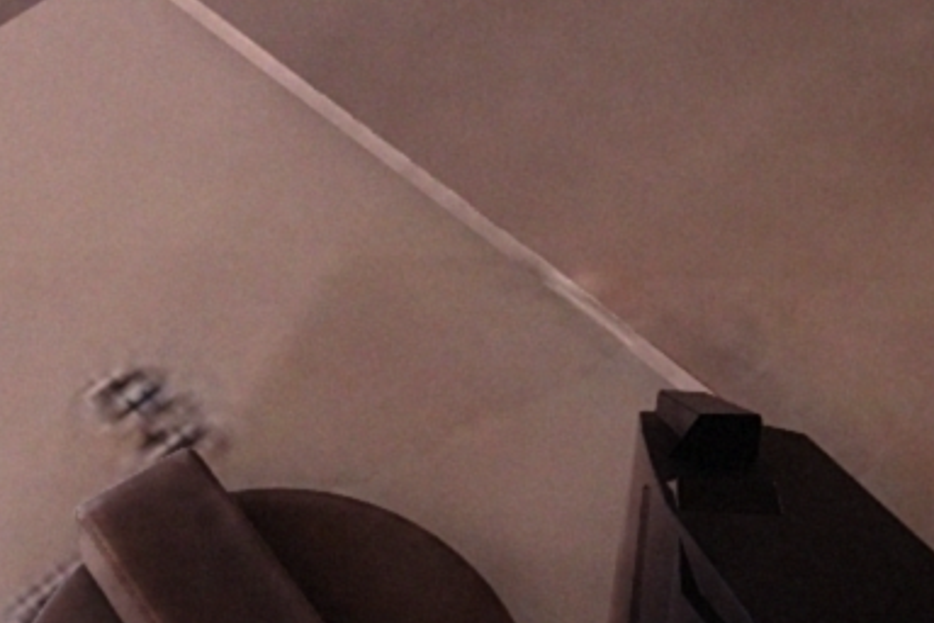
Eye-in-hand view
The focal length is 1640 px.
For the fingers to line up with the surface at (565, 171), the hand should shift 0.03 meters to the right.
Along where the gripper points, the separation between its tips and the surface at (565, 171) is 0.06 meters.
